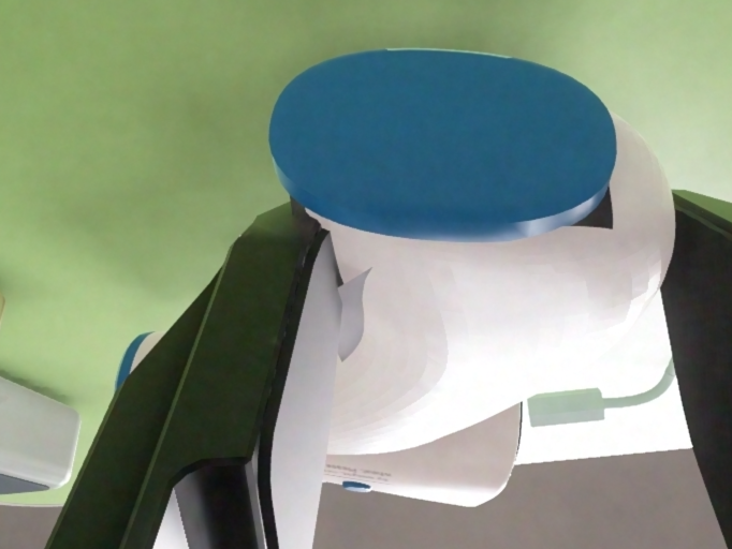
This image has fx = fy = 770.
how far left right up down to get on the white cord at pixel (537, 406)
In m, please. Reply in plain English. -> Roughly 0.023 meters to the right and 0.137 meters down.
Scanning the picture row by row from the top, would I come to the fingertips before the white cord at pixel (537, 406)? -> Yes.
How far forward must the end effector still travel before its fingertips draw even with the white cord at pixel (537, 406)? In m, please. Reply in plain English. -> 0.086 meters from the fingertips.
